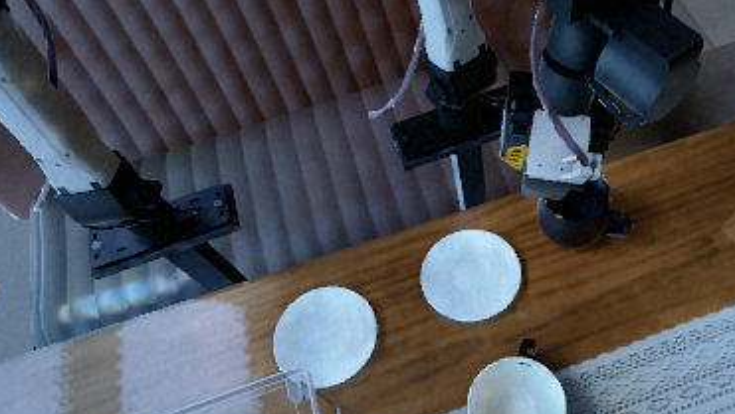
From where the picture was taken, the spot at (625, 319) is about 0.63 m away.
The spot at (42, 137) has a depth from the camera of 0.67 m.
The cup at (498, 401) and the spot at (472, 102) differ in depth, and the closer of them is the cup at (498, 401).
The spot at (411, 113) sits 1.32 m from the camera.
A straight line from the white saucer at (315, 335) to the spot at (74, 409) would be 0.31 m long.
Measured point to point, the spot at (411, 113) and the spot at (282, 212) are 0.37 m apart.
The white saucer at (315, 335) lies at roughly 0.72 m from the camera.
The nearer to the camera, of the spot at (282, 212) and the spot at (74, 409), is the spot at (74, 409).
